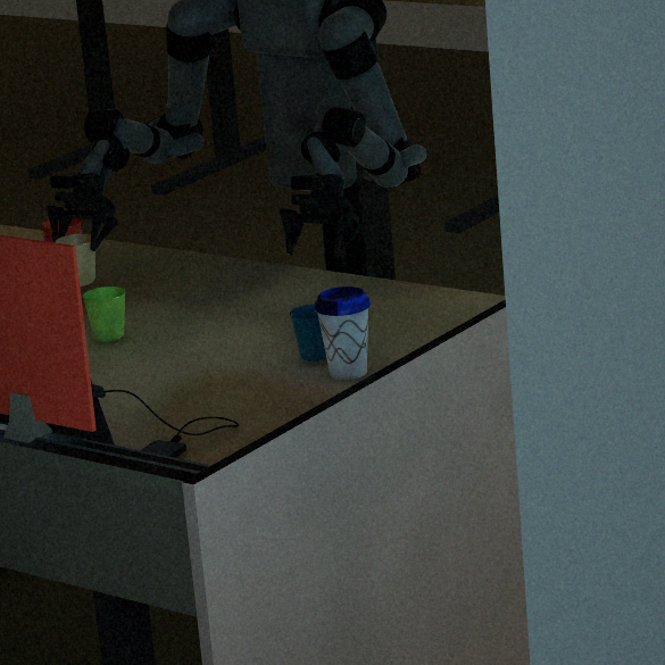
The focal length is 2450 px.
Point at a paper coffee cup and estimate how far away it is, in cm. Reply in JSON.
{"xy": [351, 365], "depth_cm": 415.3}
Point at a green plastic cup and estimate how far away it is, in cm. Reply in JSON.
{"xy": [108, 310], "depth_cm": 442.6}
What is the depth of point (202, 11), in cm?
474.8
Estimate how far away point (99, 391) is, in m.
3.83
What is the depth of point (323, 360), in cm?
426.1
